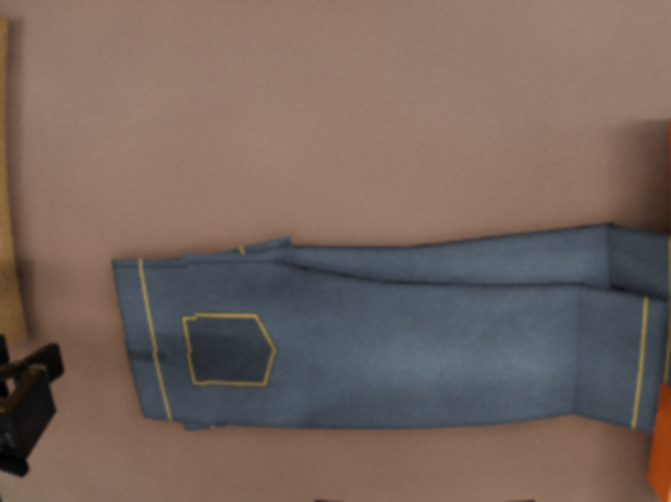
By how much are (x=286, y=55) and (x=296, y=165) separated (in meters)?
0.082

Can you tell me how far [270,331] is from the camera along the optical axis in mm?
400

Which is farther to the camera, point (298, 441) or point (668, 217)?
point (298, 441)

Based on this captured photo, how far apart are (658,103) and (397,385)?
0.983ft

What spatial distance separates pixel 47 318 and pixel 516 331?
1.378 feet

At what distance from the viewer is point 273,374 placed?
1.342 ft

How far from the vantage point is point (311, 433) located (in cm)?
42.9

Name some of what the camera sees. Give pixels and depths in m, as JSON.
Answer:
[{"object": "denim trousers", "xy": [260, 331], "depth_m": 0.401}]

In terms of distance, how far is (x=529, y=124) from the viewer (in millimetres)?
344

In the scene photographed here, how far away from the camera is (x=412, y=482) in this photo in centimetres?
42.8

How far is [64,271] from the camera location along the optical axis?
16.95 inches

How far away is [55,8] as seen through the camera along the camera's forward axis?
377 mm

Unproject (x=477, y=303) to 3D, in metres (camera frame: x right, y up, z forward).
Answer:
(0.104, -0.040, 0.371)

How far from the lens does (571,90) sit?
0.333 meters

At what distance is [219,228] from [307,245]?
0.232 ft

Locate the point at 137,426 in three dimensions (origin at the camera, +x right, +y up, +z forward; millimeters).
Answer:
(-193, -171, 458)

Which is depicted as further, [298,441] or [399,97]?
[298,441]

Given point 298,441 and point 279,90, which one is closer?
point 279,90
